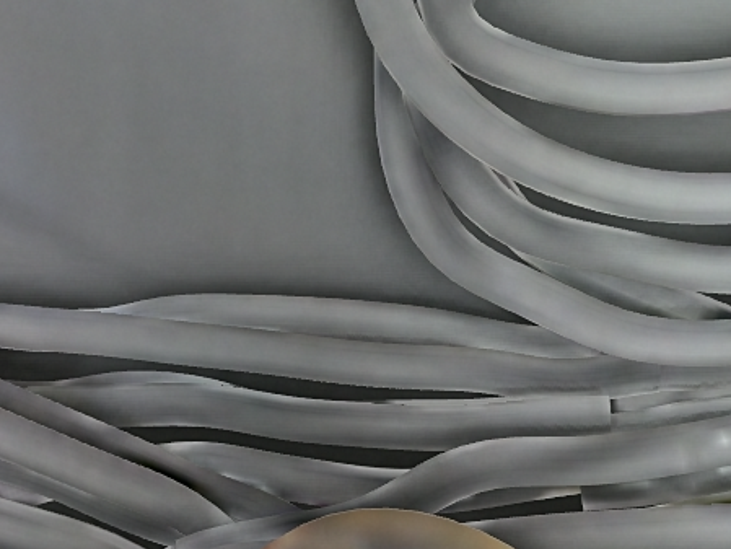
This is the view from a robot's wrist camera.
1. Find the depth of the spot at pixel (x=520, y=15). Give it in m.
about 0.108 metres
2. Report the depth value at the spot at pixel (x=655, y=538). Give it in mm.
about 91 millimetres
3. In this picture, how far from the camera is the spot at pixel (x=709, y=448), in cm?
about 9.6 centimetres
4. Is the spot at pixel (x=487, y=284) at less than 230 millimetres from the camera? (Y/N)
Y
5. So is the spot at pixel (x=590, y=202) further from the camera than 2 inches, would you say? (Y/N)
Y
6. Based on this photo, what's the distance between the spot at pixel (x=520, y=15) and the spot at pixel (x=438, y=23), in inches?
about 0.5 inches
